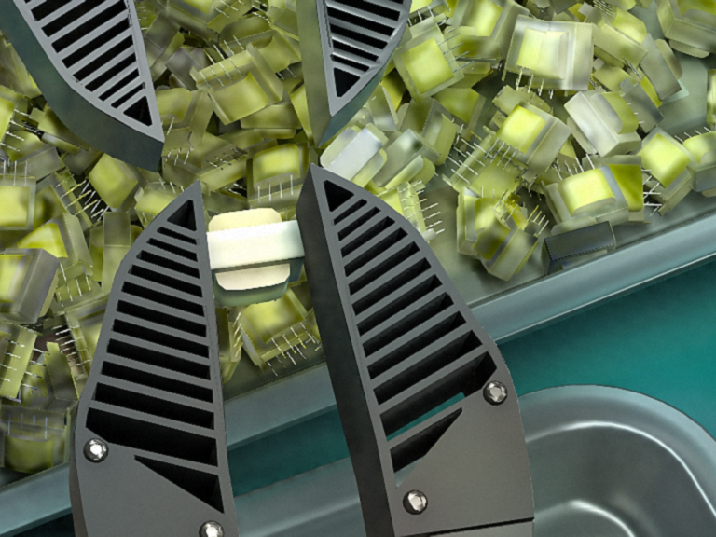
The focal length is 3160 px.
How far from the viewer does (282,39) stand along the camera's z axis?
0.813 meters

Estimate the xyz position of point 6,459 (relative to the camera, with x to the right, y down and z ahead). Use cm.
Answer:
(-8.5, 4.6, 76.7)

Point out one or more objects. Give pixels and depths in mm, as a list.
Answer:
- transformer (267, 262): 516 mm

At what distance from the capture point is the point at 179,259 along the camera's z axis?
19.32 inches

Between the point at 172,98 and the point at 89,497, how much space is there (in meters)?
0.330

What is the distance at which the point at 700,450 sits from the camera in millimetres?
761

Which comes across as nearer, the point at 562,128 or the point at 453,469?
the point at 453,469

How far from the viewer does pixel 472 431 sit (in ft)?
1.598

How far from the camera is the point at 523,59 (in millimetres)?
815

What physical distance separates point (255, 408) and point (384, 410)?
0.922ft

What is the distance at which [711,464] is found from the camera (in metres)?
0.759

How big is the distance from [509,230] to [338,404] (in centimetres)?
29.5

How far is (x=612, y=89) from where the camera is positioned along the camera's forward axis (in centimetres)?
83.4

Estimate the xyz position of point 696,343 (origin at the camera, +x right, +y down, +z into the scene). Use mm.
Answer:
(87, 19, 807)

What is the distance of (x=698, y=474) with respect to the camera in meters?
0.757

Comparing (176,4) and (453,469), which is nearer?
(453,469)

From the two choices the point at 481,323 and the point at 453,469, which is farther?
the point at 481,323

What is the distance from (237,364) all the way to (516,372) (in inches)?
2.78
